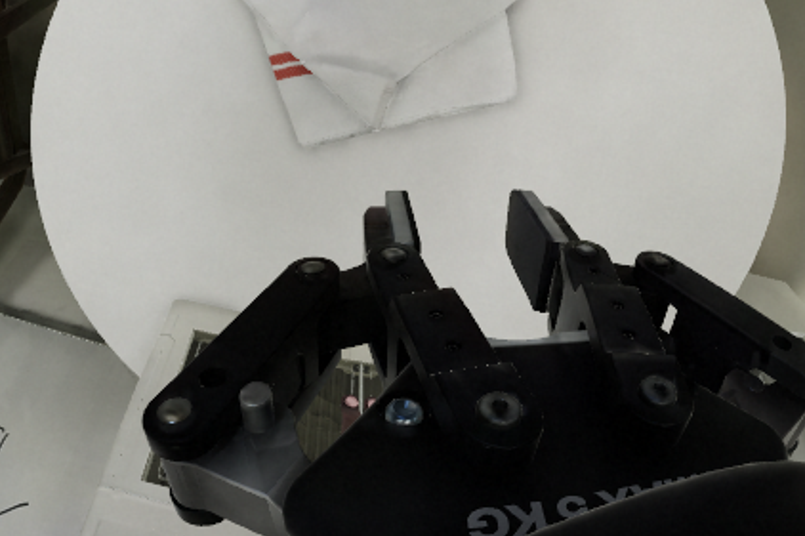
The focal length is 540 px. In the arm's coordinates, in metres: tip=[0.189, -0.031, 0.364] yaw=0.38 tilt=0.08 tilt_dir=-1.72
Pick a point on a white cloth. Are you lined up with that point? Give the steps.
White cloth: at (340, 33)
Spot straight below the gripper: (396, 34)
Error right in the picture ≈ -0.049 m
Error up in the picture ≈ 0.000 m
Picture right, in the arm's axes = (cos(yaw), sin(yaw)) = (cos(0.38), sin(0.38)) = (0.929, 0.371)
Picture up, in the arm's axes = (-sin(yaw), cos(yaw)) = (-0.371, 0.929)
Move = error right × picture right + error up × picture up = -0.049 × (0.929, 0.371) + 0.000 × (-0.371, 0.929) = (-0.046, -0.018) m
Target = tip + move = (0.189, -0.031) + (-0.046, -0.018) = (0.143, -0.049) m
Distance to move = √((-0.046)² + (-0.018)²) = 0.049 m
Lined up (within 0.02 m)? 0.049 ≥ 0.02, so no
